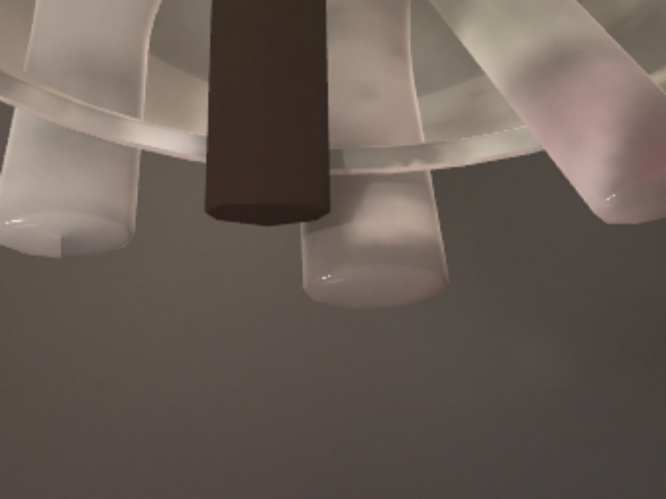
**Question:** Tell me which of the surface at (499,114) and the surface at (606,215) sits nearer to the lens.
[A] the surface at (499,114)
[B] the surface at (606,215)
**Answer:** [B] the surface at (606,215)

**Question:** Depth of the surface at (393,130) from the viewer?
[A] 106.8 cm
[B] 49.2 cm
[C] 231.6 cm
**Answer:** [B] 49.2 cm

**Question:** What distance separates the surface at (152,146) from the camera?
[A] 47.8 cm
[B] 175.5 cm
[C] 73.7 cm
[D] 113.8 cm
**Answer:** [A] 47.8 cm

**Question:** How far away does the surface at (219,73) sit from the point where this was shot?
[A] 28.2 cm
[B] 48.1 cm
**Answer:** [B] 48.1 cm

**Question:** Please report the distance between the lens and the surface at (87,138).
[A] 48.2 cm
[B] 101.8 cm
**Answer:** [A] 48.2 cm

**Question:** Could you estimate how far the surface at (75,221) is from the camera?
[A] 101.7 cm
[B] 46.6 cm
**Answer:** [B] 46.6 cm

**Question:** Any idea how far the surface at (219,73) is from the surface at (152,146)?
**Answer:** 1.2 cm

